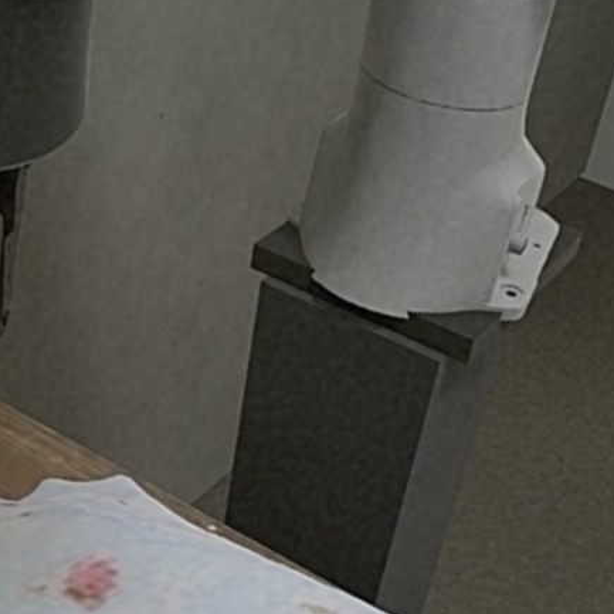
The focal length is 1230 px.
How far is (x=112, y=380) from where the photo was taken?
62.74 inches

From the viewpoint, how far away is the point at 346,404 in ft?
2.82

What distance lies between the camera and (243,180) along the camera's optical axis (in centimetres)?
169.5

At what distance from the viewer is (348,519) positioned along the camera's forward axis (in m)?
0.90

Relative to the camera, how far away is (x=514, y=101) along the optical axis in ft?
2.54

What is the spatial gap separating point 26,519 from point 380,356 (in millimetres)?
357

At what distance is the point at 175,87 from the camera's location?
147.0 cm

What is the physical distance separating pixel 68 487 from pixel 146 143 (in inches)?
36.73

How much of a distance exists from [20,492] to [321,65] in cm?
122.1

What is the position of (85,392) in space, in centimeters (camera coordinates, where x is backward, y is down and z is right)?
(-154.7, 10.7, -27.9)

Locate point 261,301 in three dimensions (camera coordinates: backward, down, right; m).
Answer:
(-0.864, -0.003, -0.032)

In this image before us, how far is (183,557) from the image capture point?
1.689 ft

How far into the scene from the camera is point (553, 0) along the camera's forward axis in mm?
758

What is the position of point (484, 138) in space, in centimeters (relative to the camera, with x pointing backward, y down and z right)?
(-77.5, -10.2, 10.9)

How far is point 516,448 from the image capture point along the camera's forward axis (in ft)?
7.27
